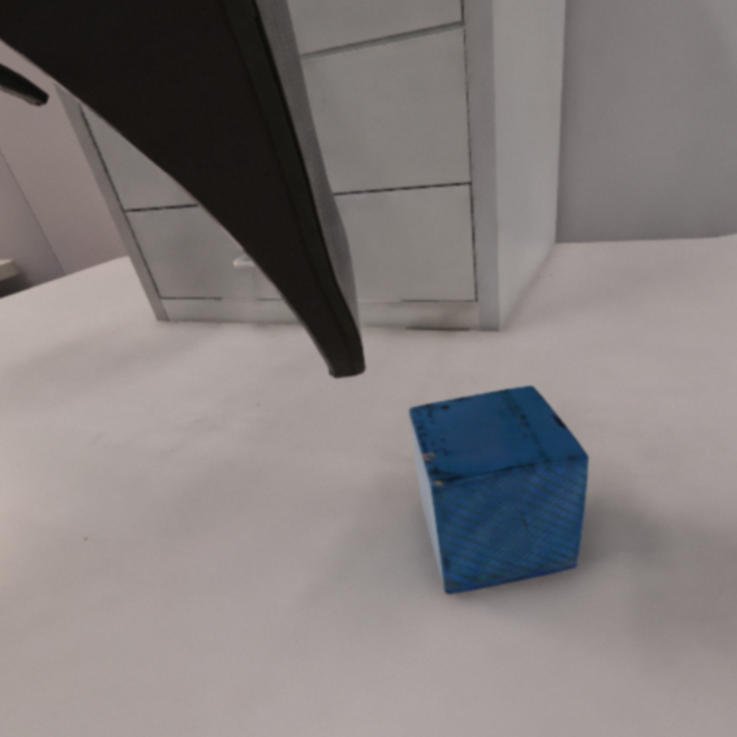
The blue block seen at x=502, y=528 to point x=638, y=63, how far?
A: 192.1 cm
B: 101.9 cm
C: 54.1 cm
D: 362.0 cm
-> C: 54.1 cm
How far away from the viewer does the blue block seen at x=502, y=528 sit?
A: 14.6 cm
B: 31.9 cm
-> A: 14.6 cm
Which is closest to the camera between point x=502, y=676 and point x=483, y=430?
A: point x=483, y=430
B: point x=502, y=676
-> B: point x=502, y=676
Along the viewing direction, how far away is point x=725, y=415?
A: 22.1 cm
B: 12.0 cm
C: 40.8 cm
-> A: 22.1 cm
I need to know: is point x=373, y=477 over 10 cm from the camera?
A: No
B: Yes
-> B: Yes
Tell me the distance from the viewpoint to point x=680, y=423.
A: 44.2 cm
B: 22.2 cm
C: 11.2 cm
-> B: 22.2 cm
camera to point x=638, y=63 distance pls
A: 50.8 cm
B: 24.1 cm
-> A: 50.8 cm
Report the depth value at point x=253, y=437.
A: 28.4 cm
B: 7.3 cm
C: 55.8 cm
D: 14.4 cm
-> A: 28.4 cm
